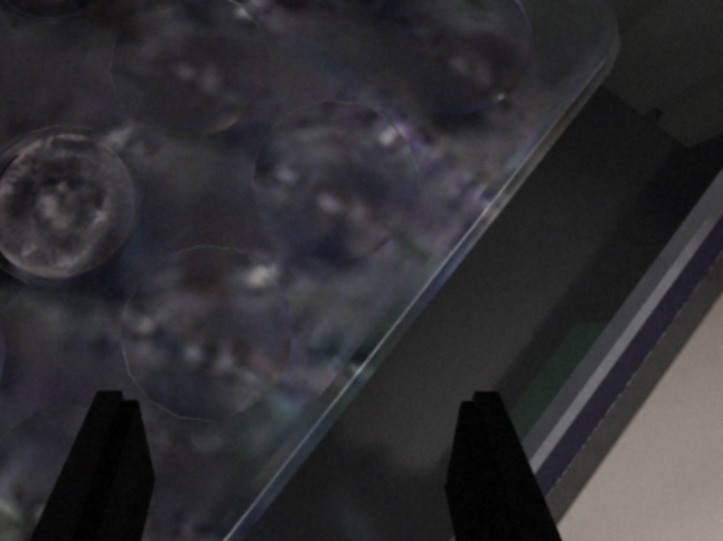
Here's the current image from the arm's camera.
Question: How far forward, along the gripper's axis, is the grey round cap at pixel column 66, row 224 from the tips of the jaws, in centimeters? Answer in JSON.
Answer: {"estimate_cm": 8}

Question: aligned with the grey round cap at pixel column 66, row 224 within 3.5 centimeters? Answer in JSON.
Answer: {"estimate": false}

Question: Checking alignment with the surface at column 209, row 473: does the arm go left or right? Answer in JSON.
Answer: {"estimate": "left"}

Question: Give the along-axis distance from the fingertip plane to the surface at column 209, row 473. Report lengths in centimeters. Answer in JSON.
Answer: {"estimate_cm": 4}

